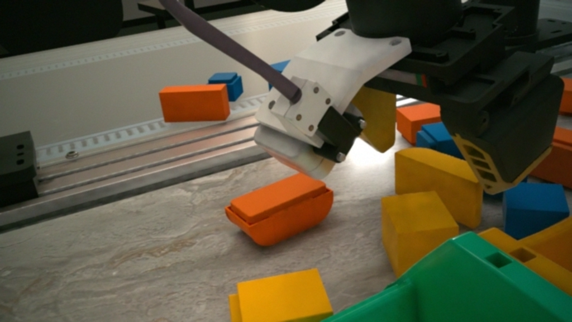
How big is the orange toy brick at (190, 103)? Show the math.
Actual size: about 6.7 cm
Endpoints: (160, 105), (229, 102)
Apparent size = sqrt((229 - 160)^2 + (105 - 102)^2) = 69 px
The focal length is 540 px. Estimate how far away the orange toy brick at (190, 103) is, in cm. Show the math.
Distance = focal length * actual size / apparent size = 540 * 6.7 / 69 = 52.4 cm
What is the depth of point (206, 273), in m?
0.317
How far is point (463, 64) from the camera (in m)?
0.244
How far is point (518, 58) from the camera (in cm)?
27.4
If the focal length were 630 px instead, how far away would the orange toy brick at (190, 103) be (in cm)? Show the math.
Distance = focal length * actual size / apparent size = 630 * 6.7 / 69 = 61.2 cm
